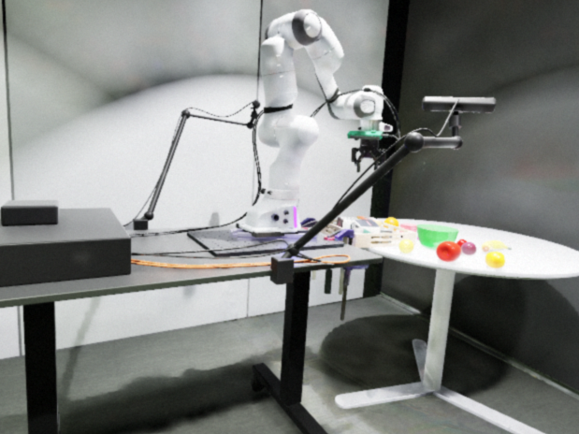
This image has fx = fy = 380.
shallower of the spot at pixel [407, 325] and the green bowl seen at [427, 240] ... The green bowl seen at [427, 240].
deeper of the spot at pixel [295, 235] and the spot at pixel [90, 166] ... The spot at pixel [90, 166].
closer to viewer the spot at pixel [253, 310] vs the spot at pixel [560, 48] ... The spot at pixel [560, 48].
lens-to-spot at pixel [115, 246] distance ... 0.84 m.
